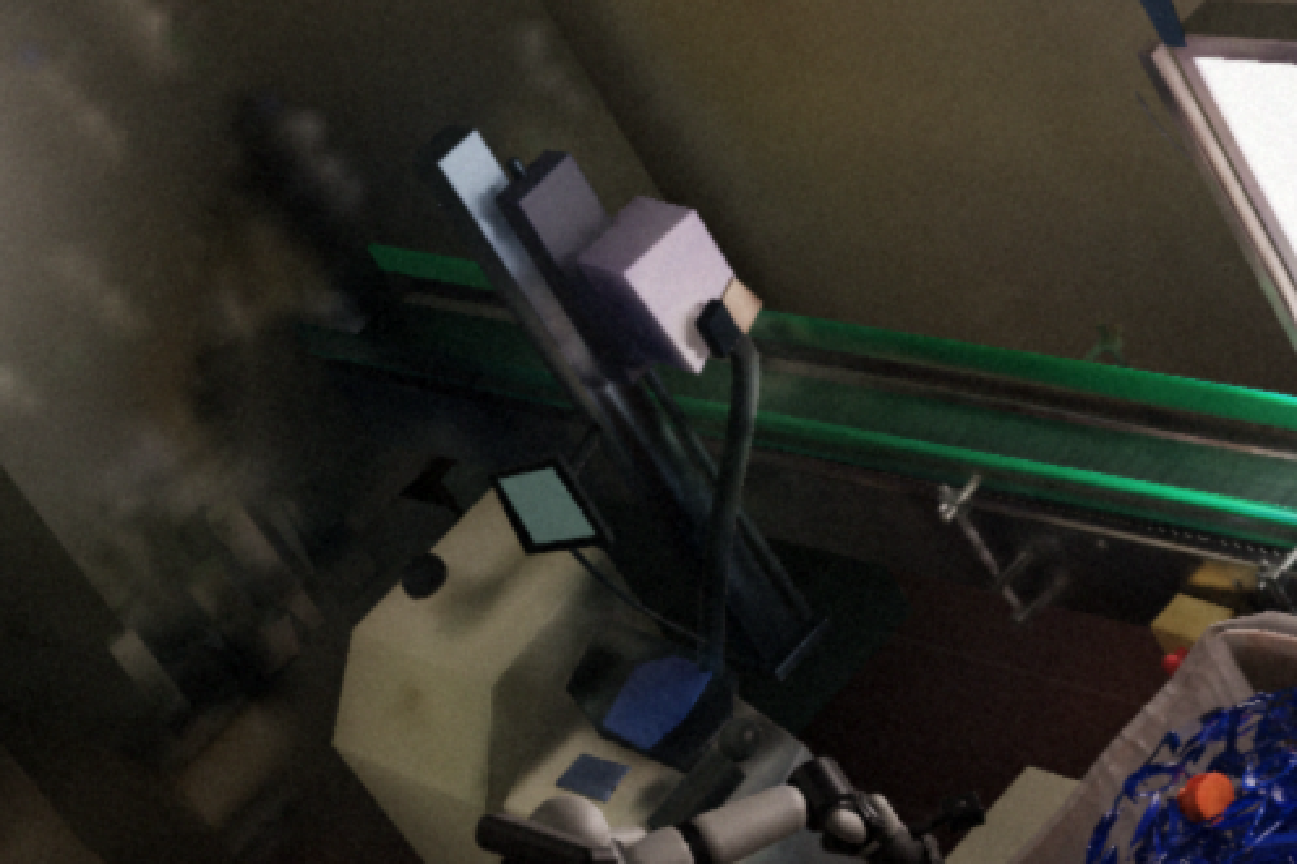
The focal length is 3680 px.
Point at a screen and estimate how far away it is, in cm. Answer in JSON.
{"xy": [536, 507], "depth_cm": 446.3}
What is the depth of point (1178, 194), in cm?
540.3
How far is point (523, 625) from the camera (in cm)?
510.8
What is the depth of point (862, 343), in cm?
491.7
